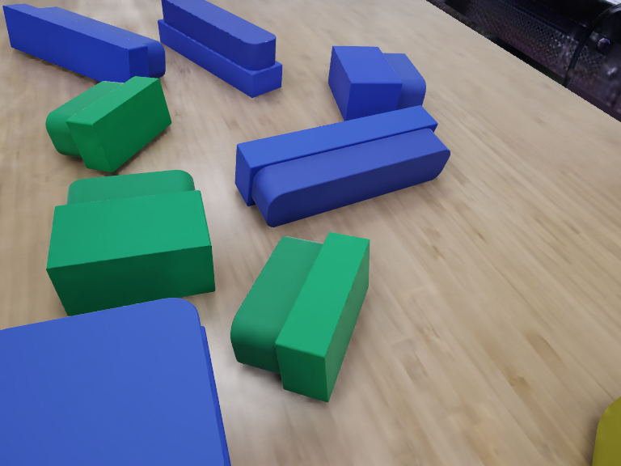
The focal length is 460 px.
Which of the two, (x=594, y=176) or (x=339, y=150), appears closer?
(x=339, y=150)

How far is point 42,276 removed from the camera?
0.697 feet

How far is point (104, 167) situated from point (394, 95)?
200 millimetres

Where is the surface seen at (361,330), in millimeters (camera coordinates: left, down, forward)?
(-23, 44, 207)

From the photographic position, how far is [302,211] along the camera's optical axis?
9.89 inches

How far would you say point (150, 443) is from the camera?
10.8cm

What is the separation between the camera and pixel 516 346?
0.208 meters

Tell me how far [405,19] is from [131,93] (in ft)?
1.173

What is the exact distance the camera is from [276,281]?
0.612ft

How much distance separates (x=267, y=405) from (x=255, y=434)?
0.012 m

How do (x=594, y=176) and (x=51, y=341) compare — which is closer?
(x=51, y=341)

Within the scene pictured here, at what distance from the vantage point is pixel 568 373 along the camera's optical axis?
0.656 ft

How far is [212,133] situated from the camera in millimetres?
311

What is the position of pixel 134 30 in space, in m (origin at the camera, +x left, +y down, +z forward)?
(0.163, -0.188, 0.424)

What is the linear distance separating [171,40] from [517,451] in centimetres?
38.9

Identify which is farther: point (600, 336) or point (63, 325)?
point (600, 336)

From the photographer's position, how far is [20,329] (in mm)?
126
